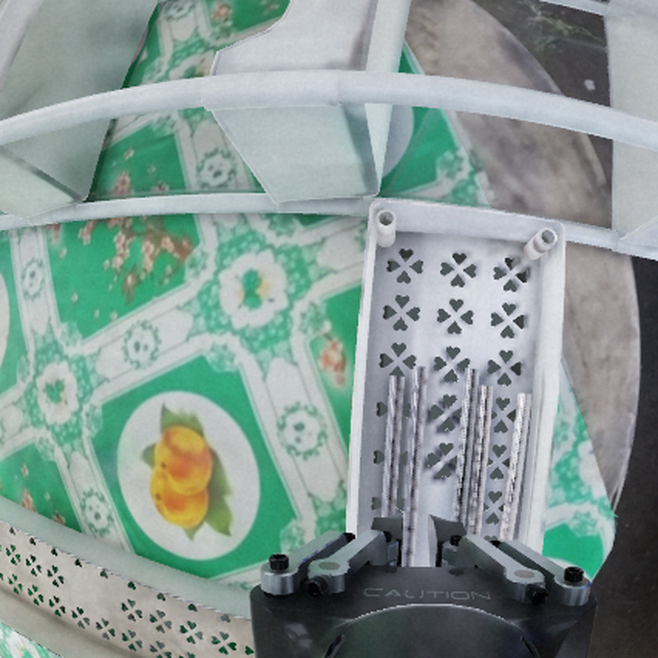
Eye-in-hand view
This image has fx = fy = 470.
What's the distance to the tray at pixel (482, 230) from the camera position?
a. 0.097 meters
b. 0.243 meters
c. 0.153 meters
b. 0.243 meters
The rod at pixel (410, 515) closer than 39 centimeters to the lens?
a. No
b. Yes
b. Yes
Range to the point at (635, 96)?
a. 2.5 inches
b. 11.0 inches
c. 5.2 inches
b. 11.0 inches
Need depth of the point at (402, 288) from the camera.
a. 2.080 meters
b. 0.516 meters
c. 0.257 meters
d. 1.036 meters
c. 0.257 meters
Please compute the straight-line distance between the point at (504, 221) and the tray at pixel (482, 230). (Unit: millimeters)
18 millimeters.
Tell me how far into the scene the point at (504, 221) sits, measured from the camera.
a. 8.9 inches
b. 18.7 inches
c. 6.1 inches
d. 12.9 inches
a. 8.9 inches
